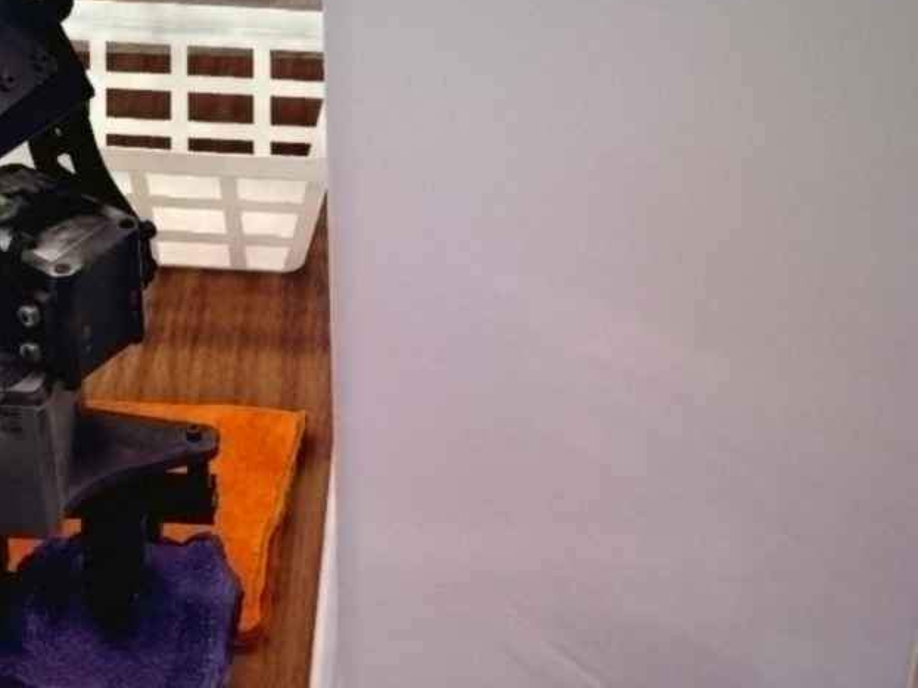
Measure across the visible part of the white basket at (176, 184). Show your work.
Physical span: about 10.0 cm
Edges: (187, 266), (199, 4)
Span in pixels = sqrt((199 - 187)^2 + (266 - 4)^2) = 262 px
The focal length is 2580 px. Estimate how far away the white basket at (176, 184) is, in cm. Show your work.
Distance = focal length * physical span / span in pixels = 2580 * 10.0 / 262 = 98.5 cm
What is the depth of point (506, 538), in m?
0.659
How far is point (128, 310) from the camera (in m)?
0.637
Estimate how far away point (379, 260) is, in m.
0.608
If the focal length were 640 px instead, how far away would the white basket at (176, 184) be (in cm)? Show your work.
Distance = focal length * physical span / span in pixels = 640 * 10.0 / 262 = 24.4 cm
